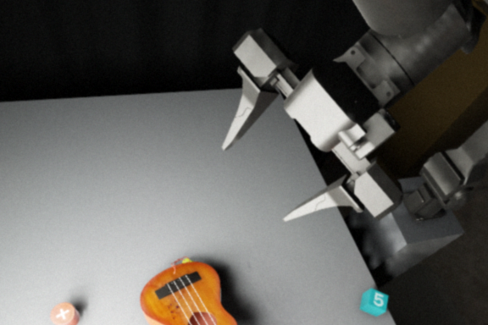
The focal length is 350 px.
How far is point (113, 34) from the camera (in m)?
0.781
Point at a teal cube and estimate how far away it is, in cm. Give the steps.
Location: (373, 305)
Edges: (369, 313), (379, 291)
Size in pixels = √((379 − 369)² + (313 − 291)²) = 24 px
True size ≈ 3.9 cm
Depth = focal length × true size ÷ size in pixels = 350 × 3.9 ÷ 24 = 56.9 cm
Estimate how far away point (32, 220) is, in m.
0.534
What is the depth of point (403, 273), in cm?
121.9
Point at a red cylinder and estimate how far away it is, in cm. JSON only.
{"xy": [66, 320], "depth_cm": 44.5}
